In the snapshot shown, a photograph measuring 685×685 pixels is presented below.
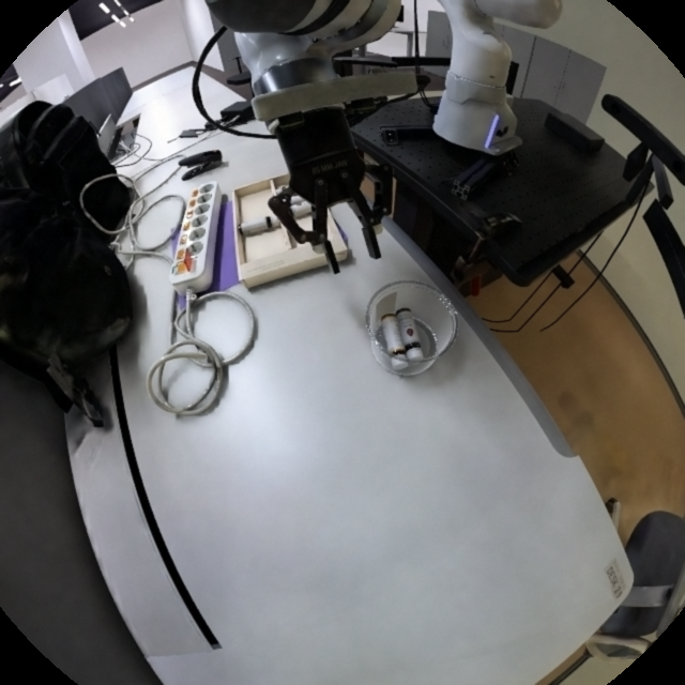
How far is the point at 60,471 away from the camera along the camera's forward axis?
326 millimetres

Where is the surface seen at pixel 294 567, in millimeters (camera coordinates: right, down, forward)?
(-60, 285, 299)

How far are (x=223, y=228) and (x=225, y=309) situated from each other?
0.698ft

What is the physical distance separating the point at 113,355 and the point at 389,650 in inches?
30.92

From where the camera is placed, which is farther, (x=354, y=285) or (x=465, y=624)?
(x=354, y=285)

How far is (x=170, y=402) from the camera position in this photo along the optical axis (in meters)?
0.40

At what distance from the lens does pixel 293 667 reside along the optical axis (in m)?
0.23

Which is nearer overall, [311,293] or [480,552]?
[480,552]

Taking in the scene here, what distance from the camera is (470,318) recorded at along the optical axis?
44.5cm

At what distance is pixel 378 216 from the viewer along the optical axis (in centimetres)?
30.4

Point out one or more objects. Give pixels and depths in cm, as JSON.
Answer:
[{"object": "white power strip", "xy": [191, 245], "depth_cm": 49.2}, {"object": "clear plastic container", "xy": [428, 305], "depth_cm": 40.6}, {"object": "black backpack", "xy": [51, 314], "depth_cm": 30.8}, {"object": "black stapler", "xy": [201, 158], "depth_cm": 64.4}]

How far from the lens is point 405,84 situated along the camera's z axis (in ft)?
0.57

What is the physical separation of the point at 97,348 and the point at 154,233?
323 millimetres

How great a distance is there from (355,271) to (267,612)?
1.762 feet

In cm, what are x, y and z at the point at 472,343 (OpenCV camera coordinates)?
(19.7, 0.1, 42.3)

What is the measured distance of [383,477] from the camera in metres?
0.35

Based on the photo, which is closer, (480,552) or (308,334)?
(480,552)

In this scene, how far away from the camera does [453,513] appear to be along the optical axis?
32.0 cm
